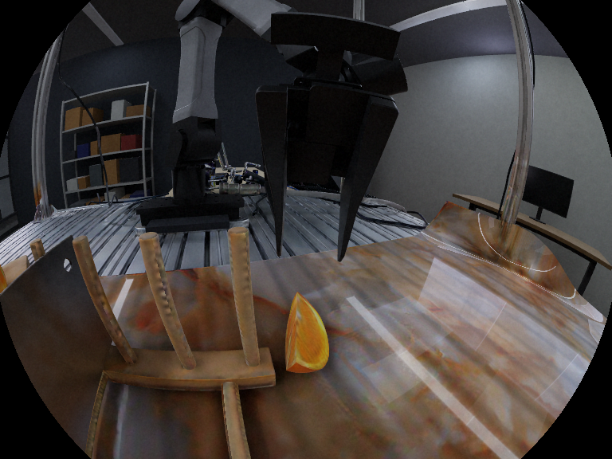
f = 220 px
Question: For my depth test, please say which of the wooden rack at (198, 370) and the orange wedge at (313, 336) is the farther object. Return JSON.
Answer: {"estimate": "orange wedge"}

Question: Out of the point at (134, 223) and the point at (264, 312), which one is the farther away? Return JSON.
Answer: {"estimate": "point at (134, 223)"}

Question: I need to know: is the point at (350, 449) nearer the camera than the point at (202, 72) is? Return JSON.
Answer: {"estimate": true}

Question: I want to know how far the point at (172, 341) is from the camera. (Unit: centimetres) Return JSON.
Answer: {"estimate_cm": 9.3}

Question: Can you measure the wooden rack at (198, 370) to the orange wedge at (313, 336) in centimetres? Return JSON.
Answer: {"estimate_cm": 8.4}

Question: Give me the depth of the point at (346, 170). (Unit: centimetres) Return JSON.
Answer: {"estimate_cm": 20.2}

